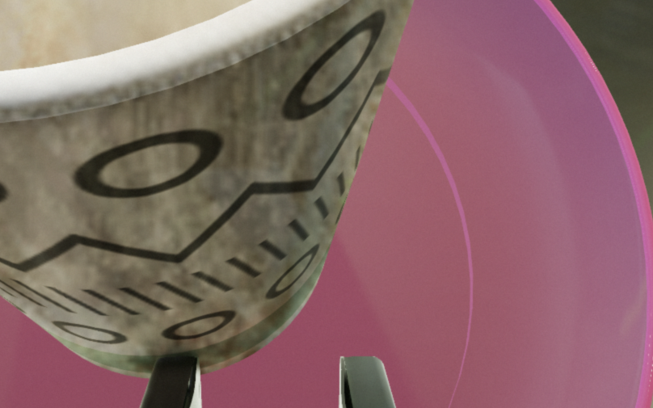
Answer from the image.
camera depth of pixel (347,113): 10 cm
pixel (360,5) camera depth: 8 cm
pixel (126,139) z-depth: 8 cm
